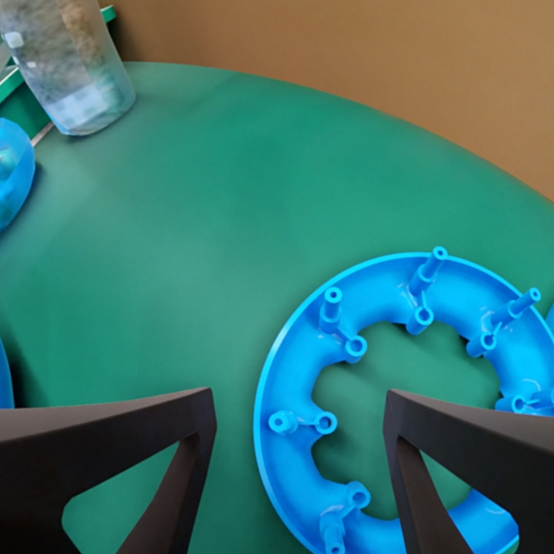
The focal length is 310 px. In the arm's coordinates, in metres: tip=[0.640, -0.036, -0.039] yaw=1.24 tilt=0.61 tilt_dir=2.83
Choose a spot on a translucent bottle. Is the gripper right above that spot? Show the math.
Translucent bottle: pixel (82, 51)
Going straight down, the gripper lands at: (300, 412)
Offset right in the picture: about -0.157 m
Offset up in the picture: about 0.205 m
Picture right, in the arm's axes = (cos(yaw), sin(yaw)) = (cos(1.24), sin(1.24)) = (0.325, 0.946)
Picture up, in the arm's axes = (-sin(yaw), cos(yaw)) = (-0.946, 0.325)
Move = offset right * picture right + offset up * picture up = -0.157 * (0.325, 0.946) + 0.205 * (-0.946, 0.325) = (-0.245, -0.082) m
Goal = tip + move = (0.640, -0.036) + (-0.245, -0.082) = (0.395, -0.118) m
Distance to move = sqrt((-0.245)^2 + (-0.082)^2) = 0.258 m
Lined up (within 0.02 m)? 0.258 >= 0.02, so no
